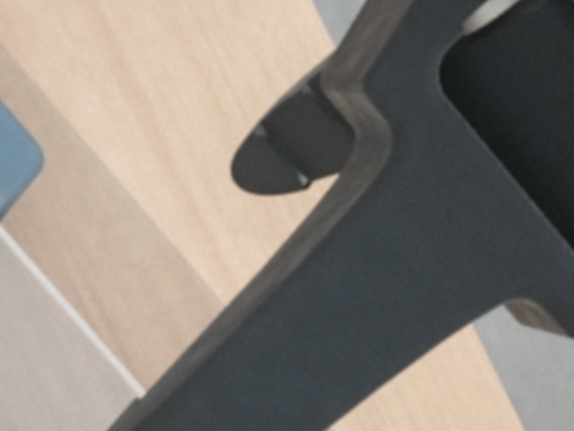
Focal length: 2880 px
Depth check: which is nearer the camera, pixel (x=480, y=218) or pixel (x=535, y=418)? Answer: Measured from the camera, the closer of pixel (x=480, y=218) and pixel (x=535, y=418) is pixel (x=480, y=218).
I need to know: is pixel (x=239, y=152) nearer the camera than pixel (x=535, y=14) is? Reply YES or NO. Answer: NO
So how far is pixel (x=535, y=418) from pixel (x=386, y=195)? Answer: The estimated distance from pixel (x=386, y=195) to pixel (x=535, y=418) is 135.5 cm.
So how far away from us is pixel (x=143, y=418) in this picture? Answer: Pixel (x=143, y=418) appears at a camera distance of 32.3 cm.
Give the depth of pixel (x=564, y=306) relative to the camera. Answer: From the lens, pixel (x=564, y=306) is about 32.8 cm away.
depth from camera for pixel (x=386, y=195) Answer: In this image, the depth of pixel (x=386, y=195) is roughly 32.2 cm.
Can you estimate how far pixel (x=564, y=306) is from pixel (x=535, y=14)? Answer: The estimated distance from pixel (x=564, y=306) to pixel (x=535, y=14) is 3.4 cm.
